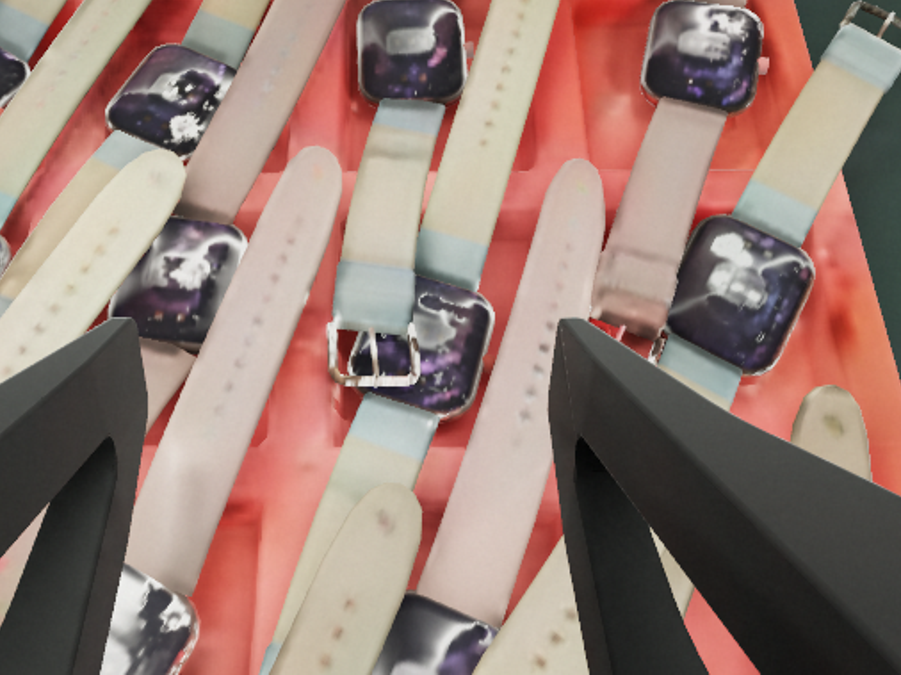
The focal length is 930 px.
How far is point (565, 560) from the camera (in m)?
0.208
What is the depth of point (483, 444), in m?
0.227
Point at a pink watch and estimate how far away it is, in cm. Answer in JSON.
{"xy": [716, 56], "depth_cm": 29.3}
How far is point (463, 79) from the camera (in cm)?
29.9
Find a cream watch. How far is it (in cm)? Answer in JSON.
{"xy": [506, 50], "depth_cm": 28.7}
